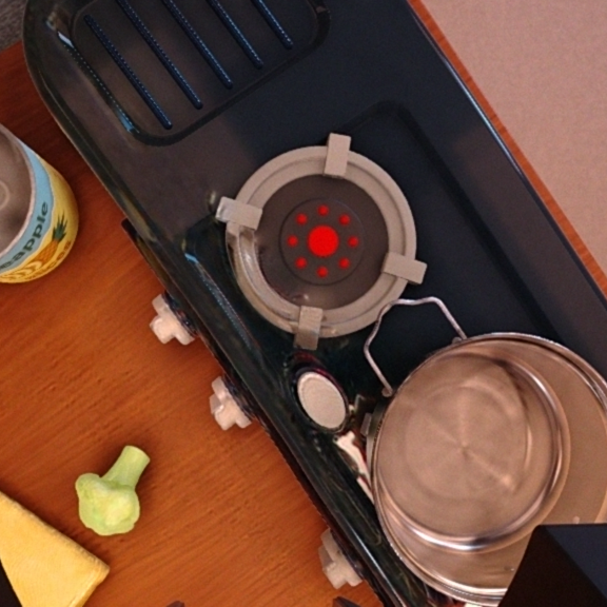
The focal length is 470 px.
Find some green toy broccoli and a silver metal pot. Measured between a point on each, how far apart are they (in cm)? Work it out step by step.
Green toy broccoli: pixel (112, 494), depth ≈ 20.9 cm
Silver metal pot: pixel (441, 473), depth ≈ 20.1 cm
Difference in the image plane ≈ 14.2 cm
Depth difference = 20.9 - 20.1 = 0.8 cm
Distance = √(difference in the image plane² + depth difference²) = √(14.2² + 0.8²) = 14.2 cm
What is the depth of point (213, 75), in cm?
20.6
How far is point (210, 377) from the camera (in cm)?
24.6
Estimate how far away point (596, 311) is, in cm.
21.2
